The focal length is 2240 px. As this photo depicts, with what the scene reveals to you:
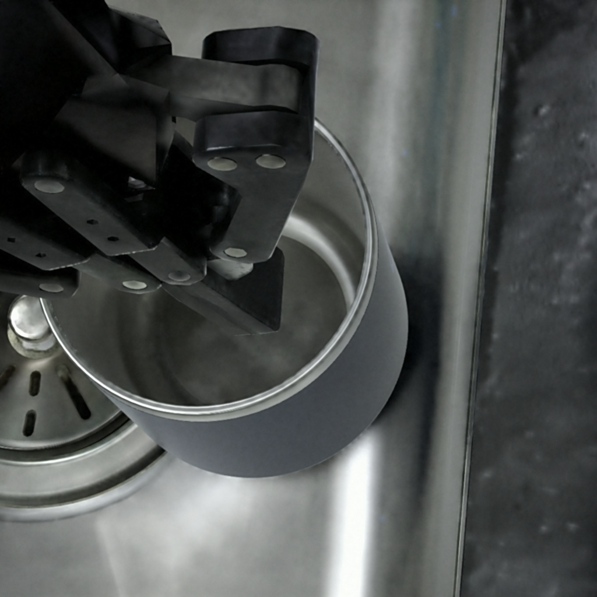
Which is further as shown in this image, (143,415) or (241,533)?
(241,533)

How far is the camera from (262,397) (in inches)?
22.16

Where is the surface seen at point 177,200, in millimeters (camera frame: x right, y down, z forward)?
(-27, -22, 491)

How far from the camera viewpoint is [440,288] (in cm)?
66.0

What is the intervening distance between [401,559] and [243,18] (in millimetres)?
177

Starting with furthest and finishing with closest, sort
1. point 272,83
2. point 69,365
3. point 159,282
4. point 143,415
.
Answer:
point 69,365 > point 143,415 > point 159,282 > point 272,83

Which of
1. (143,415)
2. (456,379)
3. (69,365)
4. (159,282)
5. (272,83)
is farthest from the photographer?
(69,365)

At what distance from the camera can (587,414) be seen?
52.2 centimetres

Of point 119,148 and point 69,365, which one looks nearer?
point 119,148

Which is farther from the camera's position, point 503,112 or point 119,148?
point 503,112

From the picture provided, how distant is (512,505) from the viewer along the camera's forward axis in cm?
51.6

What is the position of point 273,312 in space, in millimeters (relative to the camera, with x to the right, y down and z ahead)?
(-6, 3, 529)

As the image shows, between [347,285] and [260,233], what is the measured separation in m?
0.18

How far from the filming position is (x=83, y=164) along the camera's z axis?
1.477 feet

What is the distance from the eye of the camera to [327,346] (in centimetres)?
56.4

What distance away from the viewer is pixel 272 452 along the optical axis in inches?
24.28

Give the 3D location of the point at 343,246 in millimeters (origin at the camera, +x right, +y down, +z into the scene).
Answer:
(13, -15, 655)

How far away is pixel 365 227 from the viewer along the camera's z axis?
0.57m

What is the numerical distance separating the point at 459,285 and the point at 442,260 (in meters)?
0.02

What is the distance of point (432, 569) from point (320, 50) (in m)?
0.17

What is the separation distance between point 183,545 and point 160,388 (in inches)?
1.86

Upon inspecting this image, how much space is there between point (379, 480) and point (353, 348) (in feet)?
0.28

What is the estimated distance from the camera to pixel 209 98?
43.5 centimetres
